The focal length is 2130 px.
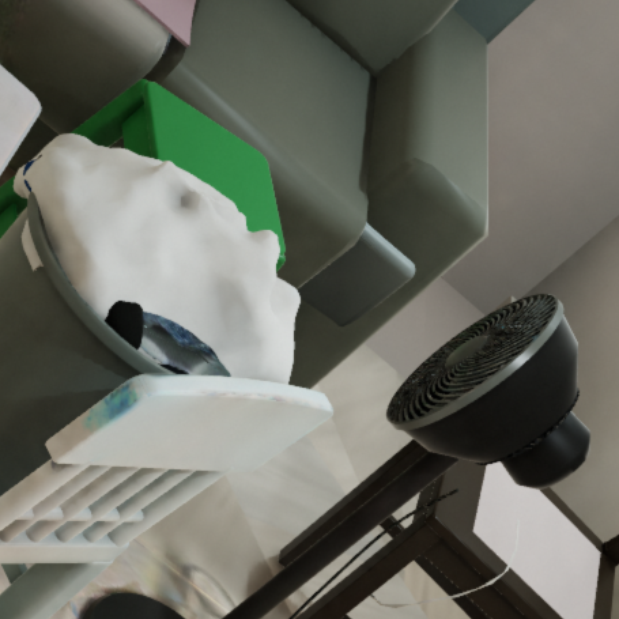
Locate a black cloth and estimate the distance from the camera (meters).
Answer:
[119, 314], 2.392 meters

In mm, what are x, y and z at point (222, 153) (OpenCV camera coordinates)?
(-134, -241, 3276)

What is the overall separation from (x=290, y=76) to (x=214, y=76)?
0.906 feet

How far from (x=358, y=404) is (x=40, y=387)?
1.74 metres

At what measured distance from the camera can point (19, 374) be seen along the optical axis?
2.45 metres

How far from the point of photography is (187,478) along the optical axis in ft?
8.59

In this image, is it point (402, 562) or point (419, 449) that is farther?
point (419, 449)

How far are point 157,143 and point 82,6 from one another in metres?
0.38

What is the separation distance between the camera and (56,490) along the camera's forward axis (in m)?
2.47

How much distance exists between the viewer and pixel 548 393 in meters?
2.70

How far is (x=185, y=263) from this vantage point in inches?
96.98

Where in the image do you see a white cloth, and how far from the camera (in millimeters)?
(169, 216), 2466 millimeters

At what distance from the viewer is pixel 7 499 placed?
2.44 m

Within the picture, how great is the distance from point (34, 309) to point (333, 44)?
172.4cm

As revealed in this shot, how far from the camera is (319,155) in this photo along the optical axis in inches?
142.60

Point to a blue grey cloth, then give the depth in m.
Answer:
[169,344], 2.437 m

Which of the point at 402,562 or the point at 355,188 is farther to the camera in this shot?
the point at 355,188

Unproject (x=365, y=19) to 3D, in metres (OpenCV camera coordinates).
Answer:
(0.105, -0.546, 4.004)

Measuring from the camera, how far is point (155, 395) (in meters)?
2.30

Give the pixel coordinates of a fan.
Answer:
[482,419]
